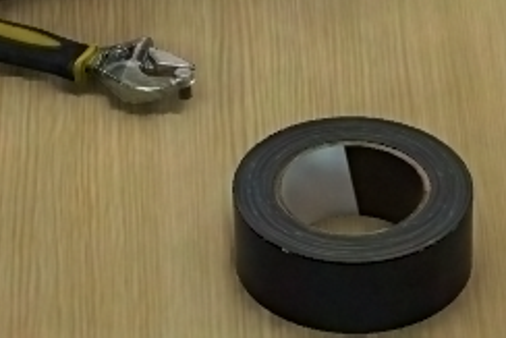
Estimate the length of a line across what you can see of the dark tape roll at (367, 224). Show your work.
Physical size ~ 12.4 cm
Edges: (234, 224), (472, 224)
Size in pixels = 472 - 234 = 238 px
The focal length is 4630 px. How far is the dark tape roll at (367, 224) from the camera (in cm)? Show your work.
Depth = focal length * physical size / size in pixels = 4630 * 12.4 / 238 = 241.2 cm
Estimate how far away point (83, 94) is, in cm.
259.9
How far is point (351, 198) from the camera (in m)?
2.495
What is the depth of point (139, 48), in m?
2.599
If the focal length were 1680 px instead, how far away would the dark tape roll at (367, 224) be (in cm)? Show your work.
Depth = focal length * physical size / size in pixels = 1680 * 12.4 / 238 = 87.5 cm
